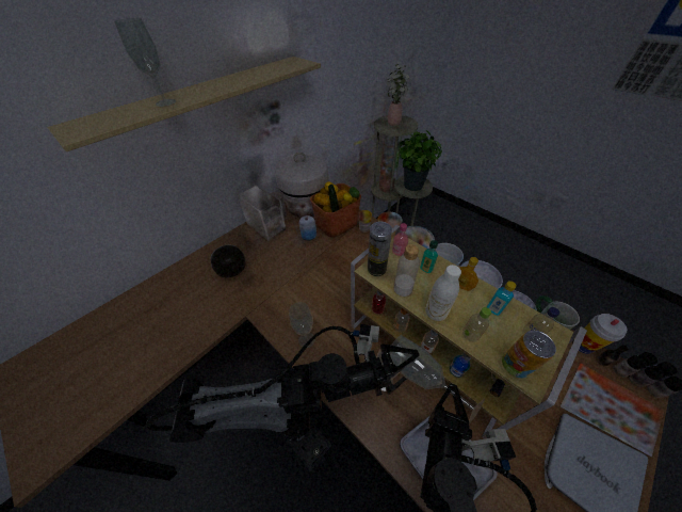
Tell me the distance between point x=614, y=426 and point x=125, y=432.
A. 210.9 cm
B. 402.9 cm
C. 110.4 cm
Answer: A.
What's the length of the vector from the orange white sheet @ x=616, y=412 to the silver black drink can @ x=377, y=260?
A. 85.7 cm
B. 245.3 cm
C. 50.7 cm
D. 145.0 cm
Answer: A.
Of the two, the light grey daybook @ x=578, y=468 and the printed can @ x=524, y=349, which is closest to the camera?
A. the light grey daybook
B. the printed can
Answer: B.
Checking: how far is the silver black drink can @ x=377, y=260 from my camera right now?
A. 71.5 cm
B. 111.6 cm
C. 45.8 cm
D. 174.4 cm
Answer: A.
point x=325, y=210 further than 300 cm from cam
A. No
B. Yes
Answer: A.
50 cm: is the orange white sheet @ x=616, y=412 farther than that from the camera?
A. Yes
B. No
Answer: A.
